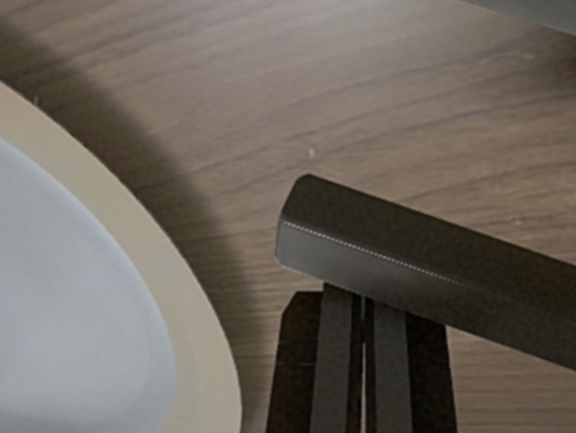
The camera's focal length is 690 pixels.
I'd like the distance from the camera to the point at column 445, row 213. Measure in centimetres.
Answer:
20.0 cm
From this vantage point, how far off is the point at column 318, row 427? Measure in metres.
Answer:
0.099 m
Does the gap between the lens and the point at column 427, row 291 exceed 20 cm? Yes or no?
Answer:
No
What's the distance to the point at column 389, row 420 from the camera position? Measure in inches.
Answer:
3.9 in
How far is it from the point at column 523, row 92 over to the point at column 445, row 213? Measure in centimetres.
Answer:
4.6 cm
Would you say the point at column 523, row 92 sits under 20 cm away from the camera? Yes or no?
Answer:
Yes
